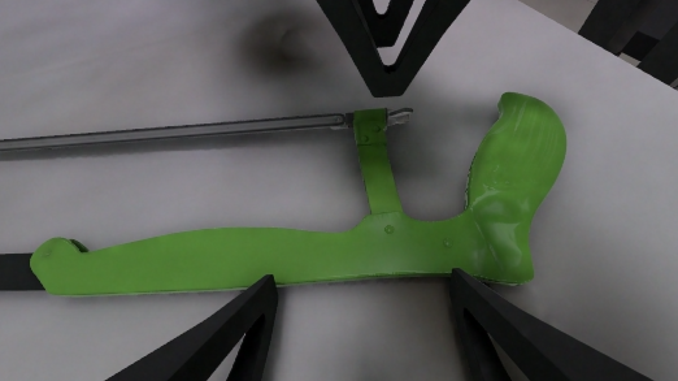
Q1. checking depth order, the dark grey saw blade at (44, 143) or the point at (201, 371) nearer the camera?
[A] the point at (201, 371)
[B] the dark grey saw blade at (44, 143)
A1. A

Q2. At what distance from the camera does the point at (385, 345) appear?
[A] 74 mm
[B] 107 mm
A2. B

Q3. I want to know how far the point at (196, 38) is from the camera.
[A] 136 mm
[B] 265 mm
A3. B

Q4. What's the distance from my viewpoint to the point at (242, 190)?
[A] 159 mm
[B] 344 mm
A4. A

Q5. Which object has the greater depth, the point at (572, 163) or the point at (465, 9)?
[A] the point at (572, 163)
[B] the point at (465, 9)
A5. B

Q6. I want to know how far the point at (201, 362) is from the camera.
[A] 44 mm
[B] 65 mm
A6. B

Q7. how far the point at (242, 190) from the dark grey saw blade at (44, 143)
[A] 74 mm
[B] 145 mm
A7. B

